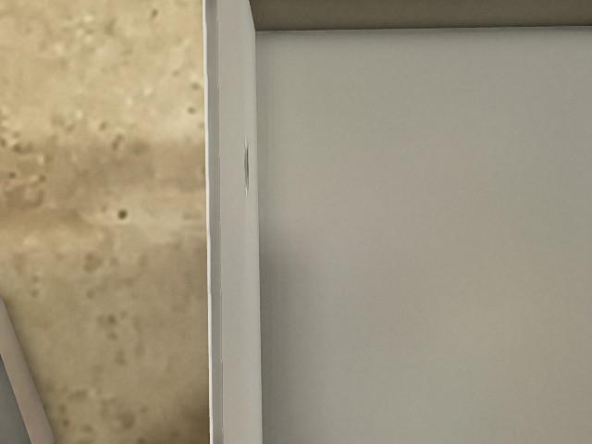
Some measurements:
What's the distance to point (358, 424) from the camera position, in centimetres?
15.6
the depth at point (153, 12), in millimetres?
319
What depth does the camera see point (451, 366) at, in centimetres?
15.7
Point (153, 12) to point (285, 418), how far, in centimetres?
22.9
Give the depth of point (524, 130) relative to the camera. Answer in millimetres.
161
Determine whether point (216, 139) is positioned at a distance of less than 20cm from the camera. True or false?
True.
